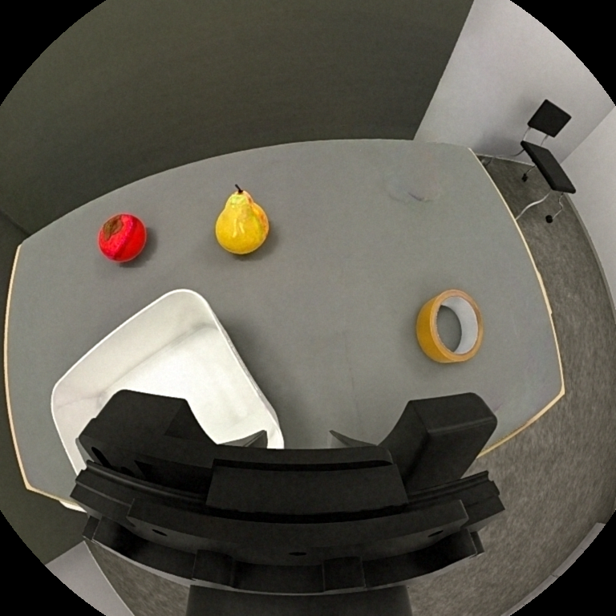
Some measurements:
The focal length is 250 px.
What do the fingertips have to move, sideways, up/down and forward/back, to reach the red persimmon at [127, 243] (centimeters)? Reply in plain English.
25.2 centimeters to the left, 10.4 centimeters up and 21.4 centimeters forward, relative to the hand.
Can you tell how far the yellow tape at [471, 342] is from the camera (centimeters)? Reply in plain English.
I'd say 30.1 centimeters.
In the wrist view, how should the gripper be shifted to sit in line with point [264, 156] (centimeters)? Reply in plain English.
Translate 6.3 centimeters to the left and 23.4 centimeters up.
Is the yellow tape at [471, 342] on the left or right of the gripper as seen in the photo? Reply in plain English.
Going by the photo, right.
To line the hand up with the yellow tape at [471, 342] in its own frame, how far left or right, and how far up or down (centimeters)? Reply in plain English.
The alignment correction needed for the yellow tape at [471, 342] in the gripper's own frame is 23.8 centimeters to the right and 2.9 centimeters down.
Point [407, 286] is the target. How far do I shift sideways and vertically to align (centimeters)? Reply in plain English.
You'd go 15.9 centimeters to the right and 2.5 centimeters up.
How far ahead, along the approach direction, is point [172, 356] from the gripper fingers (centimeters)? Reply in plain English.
16.1 centimeters or so.
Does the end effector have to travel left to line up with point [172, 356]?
Yes
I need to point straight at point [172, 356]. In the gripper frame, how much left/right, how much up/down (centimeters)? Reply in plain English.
The alignment correction needed for point [172, 356] in the tool frame is 17.4 centimeters to the left and 4.9 centimeters down.
